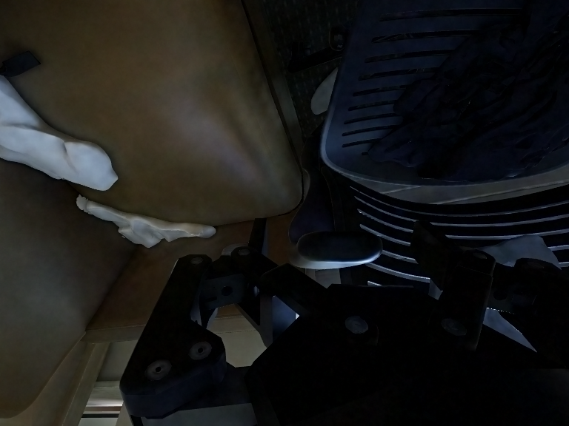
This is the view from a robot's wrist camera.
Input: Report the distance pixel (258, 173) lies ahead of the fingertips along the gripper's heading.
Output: 41.4 centimetres
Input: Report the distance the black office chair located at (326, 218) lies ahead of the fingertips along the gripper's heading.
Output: 17.7 centimetres
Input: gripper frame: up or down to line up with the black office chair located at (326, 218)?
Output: down
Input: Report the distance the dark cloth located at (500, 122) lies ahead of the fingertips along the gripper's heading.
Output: 27.5 centimetres
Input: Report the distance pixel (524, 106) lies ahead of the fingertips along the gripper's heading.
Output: 26.0 centimetres
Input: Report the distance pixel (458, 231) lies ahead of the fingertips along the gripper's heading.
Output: 24.9 centimetres
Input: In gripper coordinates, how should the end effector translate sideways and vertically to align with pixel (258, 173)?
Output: 8.9 centimetres left, 7.2 centimetres down
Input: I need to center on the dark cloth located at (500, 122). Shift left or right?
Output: right
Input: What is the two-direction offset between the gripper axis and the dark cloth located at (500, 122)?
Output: 29.3 centimetres right, 4.2 centimetres up
